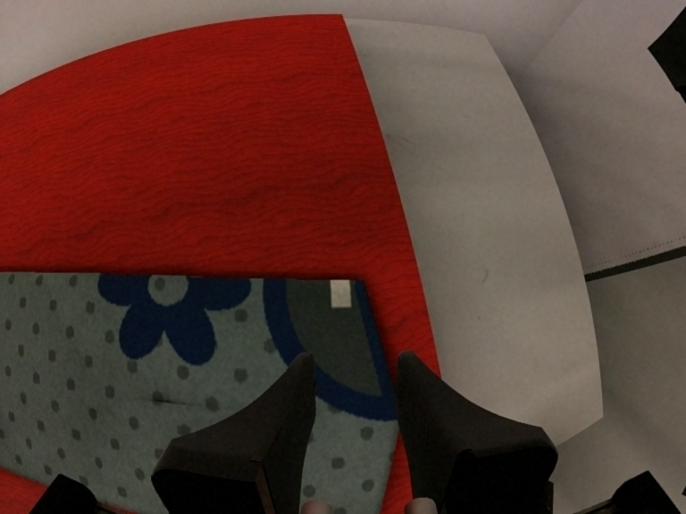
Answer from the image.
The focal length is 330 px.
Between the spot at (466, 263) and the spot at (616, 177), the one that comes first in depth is the spot at (466, 263).
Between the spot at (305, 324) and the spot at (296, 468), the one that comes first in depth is the spot at (296, 468).
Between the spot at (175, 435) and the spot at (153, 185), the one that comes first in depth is the spot at (175, 435).
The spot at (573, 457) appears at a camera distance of 571 millimeters.
